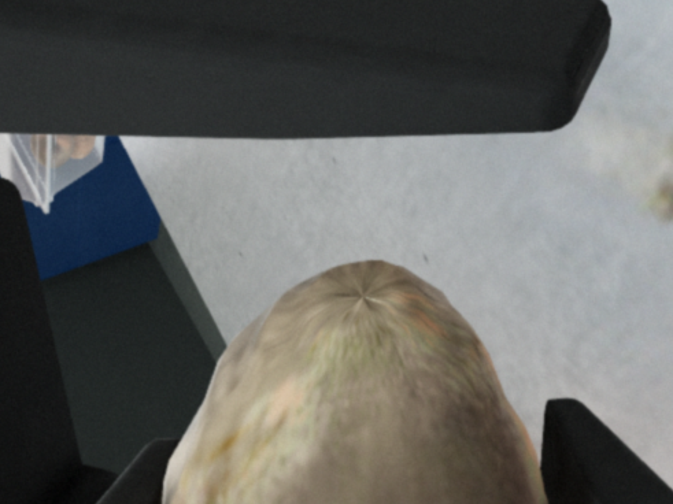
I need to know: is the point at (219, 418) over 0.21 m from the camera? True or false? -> false
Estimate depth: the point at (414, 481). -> approx. 7.8 cm
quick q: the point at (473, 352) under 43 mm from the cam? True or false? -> false
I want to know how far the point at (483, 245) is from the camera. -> approx. 47.5 cm
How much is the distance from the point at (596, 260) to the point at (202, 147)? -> approx. 34.2 cm
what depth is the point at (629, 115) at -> approx. 37.5 cm
